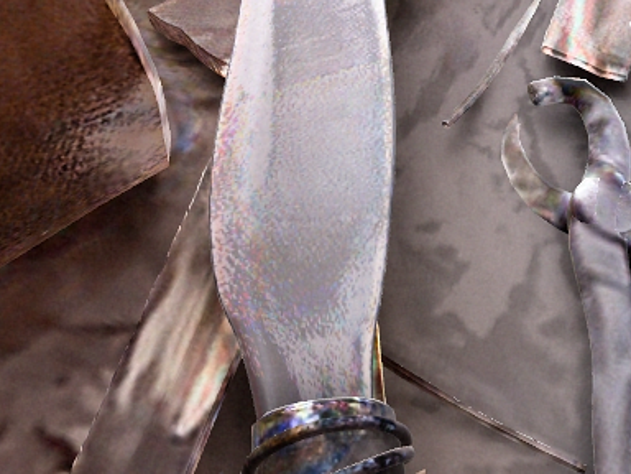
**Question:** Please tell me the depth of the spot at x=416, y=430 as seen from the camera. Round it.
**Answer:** ~0.19 meters

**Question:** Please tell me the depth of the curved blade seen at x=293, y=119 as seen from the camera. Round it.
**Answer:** ~0.19 meters

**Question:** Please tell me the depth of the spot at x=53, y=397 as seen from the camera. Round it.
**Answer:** ~0.19 meters

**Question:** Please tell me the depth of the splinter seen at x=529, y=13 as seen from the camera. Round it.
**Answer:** ~0.24 meters

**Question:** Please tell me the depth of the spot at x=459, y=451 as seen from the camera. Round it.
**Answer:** ~0.18 meters

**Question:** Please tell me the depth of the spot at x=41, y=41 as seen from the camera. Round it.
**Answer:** ~0.14 meters

